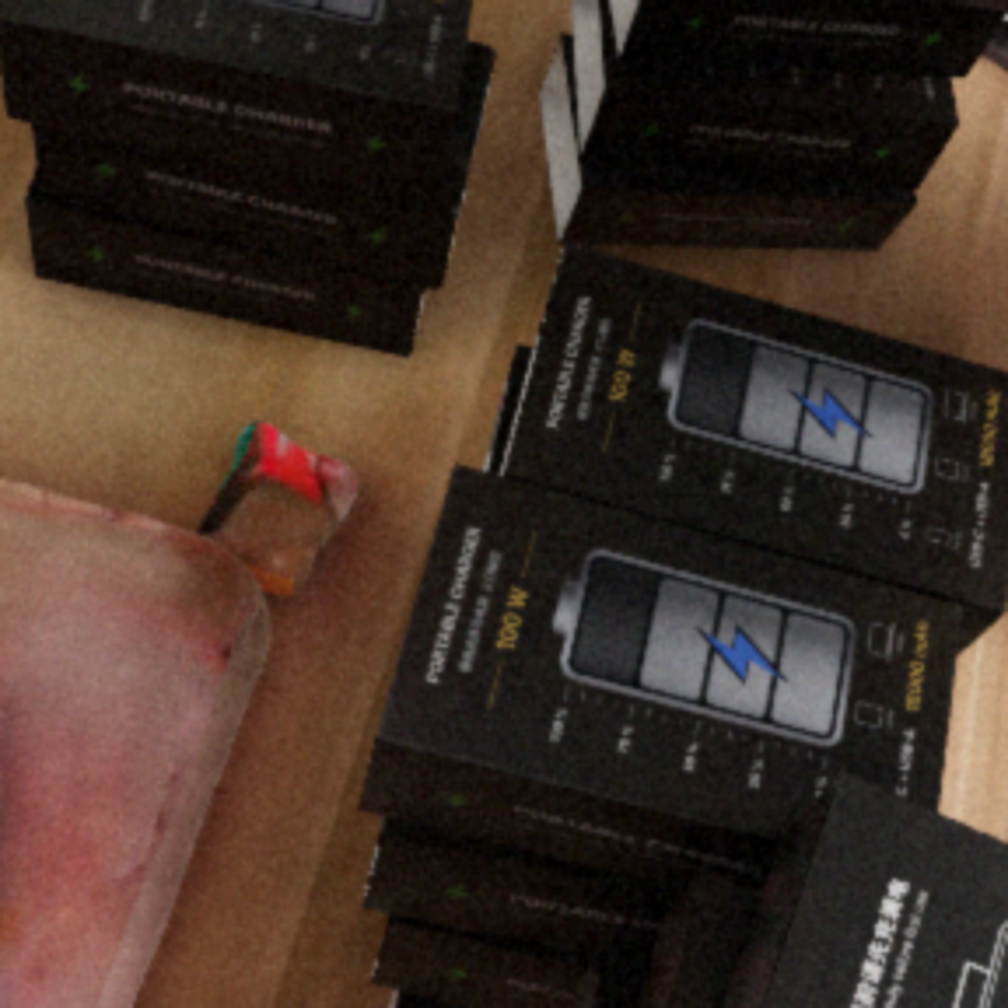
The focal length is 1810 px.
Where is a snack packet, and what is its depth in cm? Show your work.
Position in the image: (271, 537)
Edges: (247, 566), (306, 448)
Span in the image = sqrt((306 - 247)**2 + (566 - 448)**2) = 132 px
True span ~ 6.1 cm
Distance = focal length * true span / span in the image = 1810 * 6.1 / 132 = 83.6 cm
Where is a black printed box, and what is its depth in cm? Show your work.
Position in the image: (733, 701)
Edges: (406, 636), (940, 786)
Span in the image = sqrt((940 - 406)**2 + (786 - 636)**2) = 555 px
True span ~ 17.8 cm
Distance = focal length * true span / span in the image = 1810 * 17.8 / 555 = 58.1 cm
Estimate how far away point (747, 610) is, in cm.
60.1
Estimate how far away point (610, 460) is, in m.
0.61
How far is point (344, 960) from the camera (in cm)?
75.5
